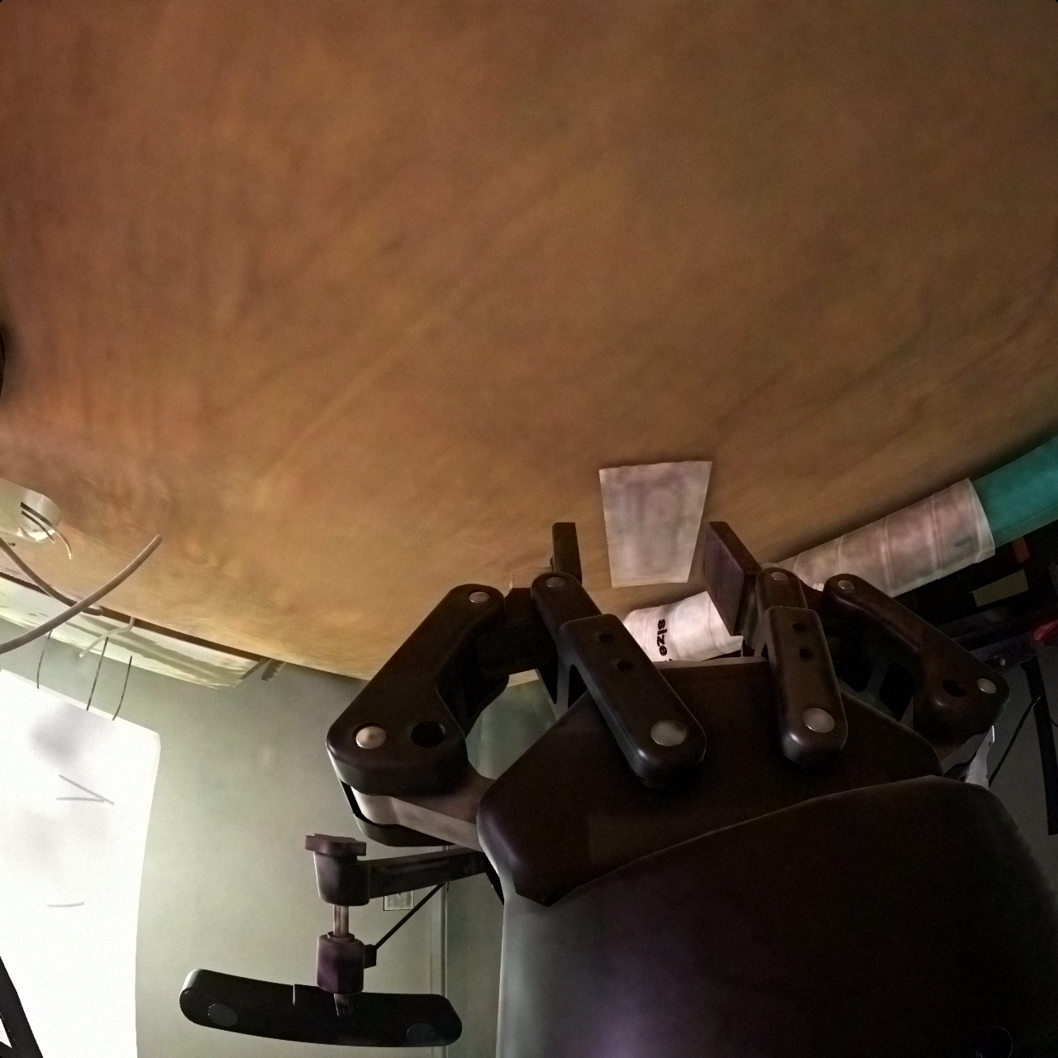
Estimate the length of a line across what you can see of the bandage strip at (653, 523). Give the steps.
Actual span ≈ 3.5 cm
Edges: (606, 527), (700, 520)
Span in the image = √((700 - 606)² + (527 - 520)²) = 94 px
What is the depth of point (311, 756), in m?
1.148
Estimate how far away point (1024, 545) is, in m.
0.412
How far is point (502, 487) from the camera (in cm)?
16.9
